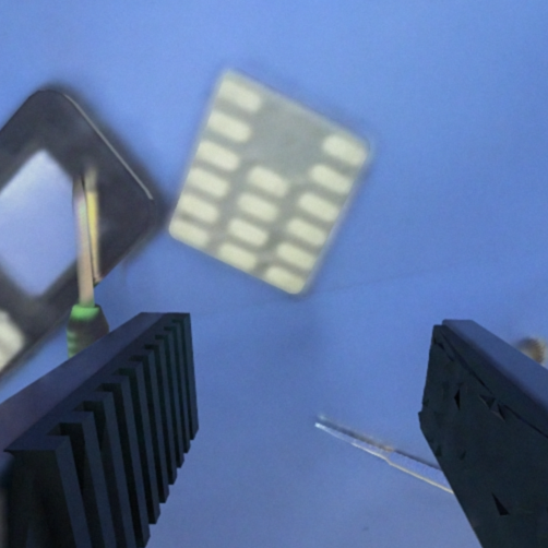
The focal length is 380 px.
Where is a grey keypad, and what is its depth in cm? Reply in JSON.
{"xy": [266, 225], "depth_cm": 11.1}
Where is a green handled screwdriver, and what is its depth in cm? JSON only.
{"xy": [92, 318], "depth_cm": 11.2}
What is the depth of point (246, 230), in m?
0.11
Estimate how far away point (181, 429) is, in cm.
6.7
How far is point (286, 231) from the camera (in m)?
0.11
